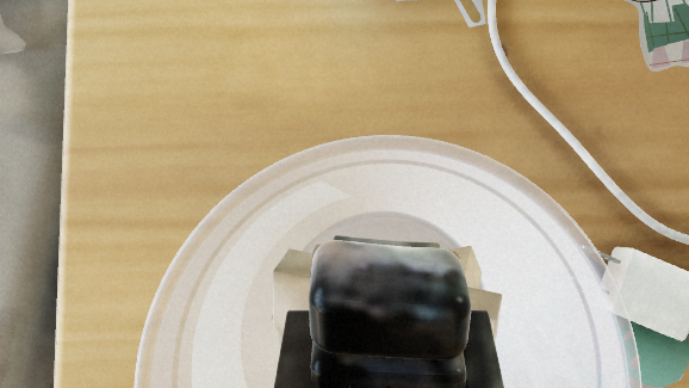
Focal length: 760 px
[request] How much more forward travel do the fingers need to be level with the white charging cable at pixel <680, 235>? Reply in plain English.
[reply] The along-axis distance from the fingertips to the white charging cable at pixel <680, 235> works out to 0.150 m.
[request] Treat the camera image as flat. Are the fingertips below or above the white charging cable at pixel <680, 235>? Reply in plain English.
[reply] The fingertips appear below the white charging cable at pixel <680, 235> in the camera image.
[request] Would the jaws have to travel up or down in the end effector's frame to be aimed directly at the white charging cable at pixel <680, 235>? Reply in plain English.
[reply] In the gripper frame, pointing straight at the white charging cable at pixel <680, 235> requires the gripper to move down.
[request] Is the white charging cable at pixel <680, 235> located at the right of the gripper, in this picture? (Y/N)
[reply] Y
